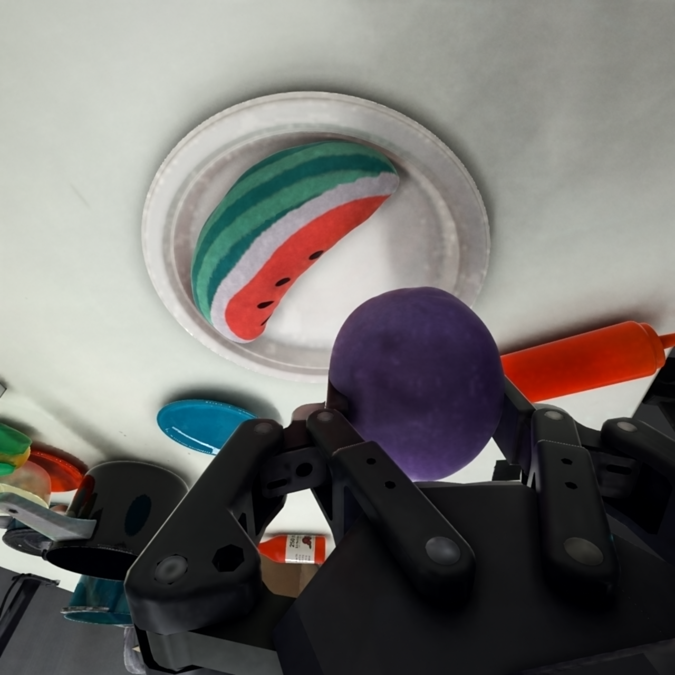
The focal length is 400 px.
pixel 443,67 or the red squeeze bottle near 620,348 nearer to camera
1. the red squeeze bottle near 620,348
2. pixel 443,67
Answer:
2
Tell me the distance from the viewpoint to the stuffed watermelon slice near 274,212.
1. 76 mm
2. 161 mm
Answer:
2
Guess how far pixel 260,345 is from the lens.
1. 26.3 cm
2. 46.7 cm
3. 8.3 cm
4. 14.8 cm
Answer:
1
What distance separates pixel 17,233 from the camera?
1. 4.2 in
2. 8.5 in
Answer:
2
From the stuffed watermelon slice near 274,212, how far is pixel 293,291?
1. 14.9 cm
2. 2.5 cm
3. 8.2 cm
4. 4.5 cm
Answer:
3
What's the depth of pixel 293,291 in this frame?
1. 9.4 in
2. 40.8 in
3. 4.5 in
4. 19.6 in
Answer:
1
